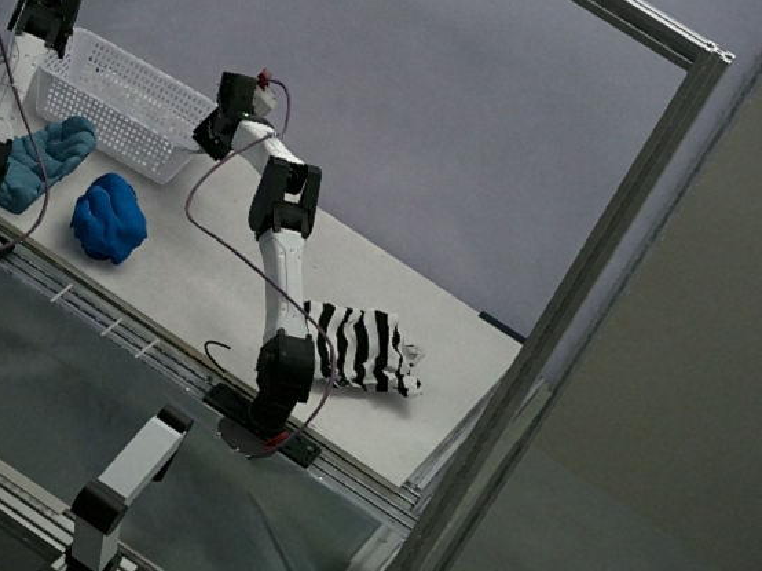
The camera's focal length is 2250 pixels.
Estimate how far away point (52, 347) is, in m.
3.50
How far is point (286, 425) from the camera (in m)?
3.61
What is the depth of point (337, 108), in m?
4.31
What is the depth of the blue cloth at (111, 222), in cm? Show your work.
True span ≈ 12.6 cm
Opposite edges: (84, 195), (136, 247)
Apparent span = √((136 − 84)² + (247 − 195)²) = 74 px
Distance = focal length × true span / apparent span = 2250 × 12.6 / 74 = 383.1 cm
